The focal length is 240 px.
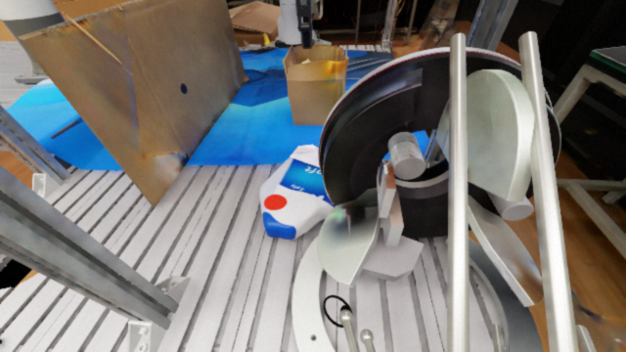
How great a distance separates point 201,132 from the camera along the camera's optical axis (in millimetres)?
586

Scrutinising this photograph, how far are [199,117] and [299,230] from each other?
0.395m

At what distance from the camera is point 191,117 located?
0.544 meters

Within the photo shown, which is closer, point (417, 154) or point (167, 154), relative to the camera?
point (417, 154)

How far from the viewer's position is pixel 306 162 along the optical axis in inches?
17.47

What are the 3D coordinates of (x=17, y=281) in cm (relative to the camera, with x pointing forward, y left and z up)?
(41.9, 51.5, -18.3)

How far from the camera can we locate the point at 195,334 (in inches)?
11.53

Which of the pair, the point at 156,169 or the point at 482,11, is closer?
the point at 482,11

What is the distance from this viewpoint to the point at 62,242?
0.188 m

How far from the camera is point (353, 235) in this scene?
0.272m

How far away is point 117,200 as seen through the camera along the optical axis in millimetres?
471

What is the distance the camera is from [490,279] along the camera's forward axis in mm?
315

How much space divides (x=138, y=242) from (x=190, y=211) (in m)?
0.087

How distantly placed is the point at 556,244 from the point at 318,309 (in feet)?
0.840

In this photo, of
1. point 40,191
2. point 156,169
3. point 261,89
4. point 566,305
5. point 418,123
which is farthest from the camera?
point 261,89

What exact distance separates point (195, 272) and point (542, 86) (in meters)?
0.413

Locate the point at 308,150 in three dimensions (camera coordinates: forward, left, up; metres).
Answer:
(0.468, 0.009, 0.050)
